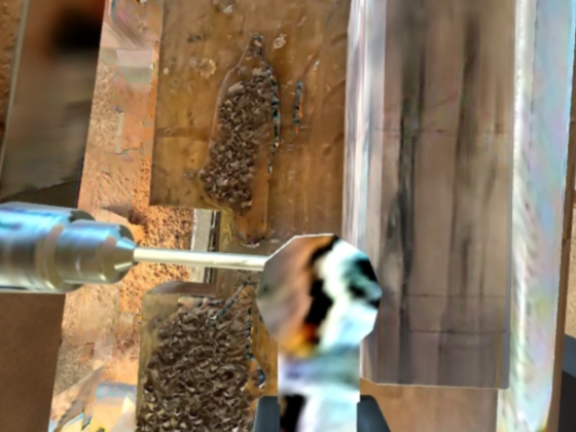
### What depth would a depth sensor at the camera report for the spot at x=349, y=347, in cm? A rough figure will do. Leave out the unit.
8

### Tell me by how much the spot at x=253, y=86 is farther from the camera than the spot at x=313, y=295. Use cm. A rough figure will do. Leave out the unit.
12

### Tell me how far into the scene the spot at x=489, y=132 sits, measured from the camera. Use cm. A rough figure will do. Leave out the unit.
13

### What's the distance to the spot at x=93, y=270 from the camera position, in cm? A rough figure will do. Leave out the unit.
17

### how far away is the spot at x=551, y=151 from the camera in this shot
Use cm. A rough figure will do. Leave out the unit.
17

